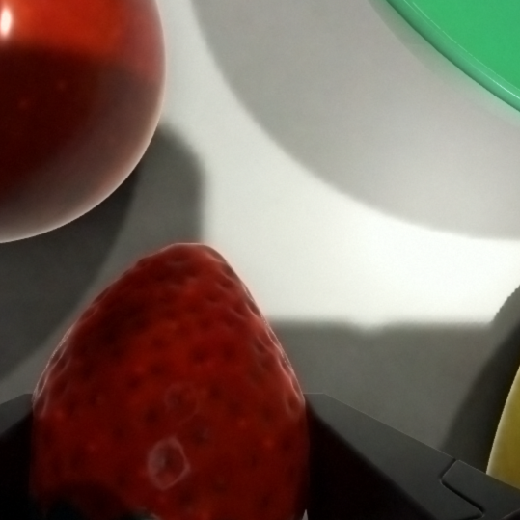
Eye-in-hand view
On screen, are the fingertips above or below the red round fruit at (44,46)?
below
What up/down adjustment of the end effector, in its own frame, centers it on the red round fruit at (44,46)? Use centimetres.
5.9 centimetres up
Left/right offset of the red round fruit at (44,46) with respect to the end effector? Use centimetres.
1.9 centimetres to the left
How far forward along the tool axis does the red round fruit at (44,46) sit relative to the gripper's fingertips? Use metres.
0.007 metres
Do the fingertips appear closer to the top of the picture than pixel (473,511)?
yes
